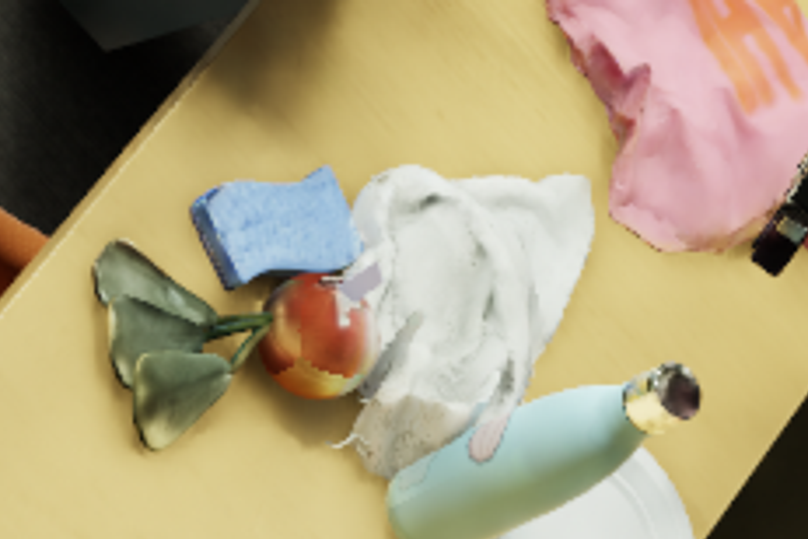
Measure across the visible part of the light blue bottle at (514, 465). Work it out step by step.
Real size ≈ 6.7 cm
Edge pixels: (492, 420), (541, 517)
Apparent size = sqrt((541 - 492)^2 + (517 - 420)^2) = 109 px
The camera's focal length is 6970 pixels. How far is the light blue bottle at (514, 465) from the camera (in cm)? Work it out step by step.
Depth = focal length * real size / apparent size = 6970 * 6.7 / 109 = 428.4 cm
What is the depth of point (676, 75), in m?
4.615
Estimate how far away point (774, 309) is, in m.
4.663
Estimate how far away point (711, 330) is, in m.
4.621
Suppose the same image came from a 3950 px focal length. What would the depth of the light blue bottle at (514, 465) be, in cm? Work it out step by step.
Depth = focal length * real size / apparent size = 3950 * 6.7 / 109 = 242.8 cm
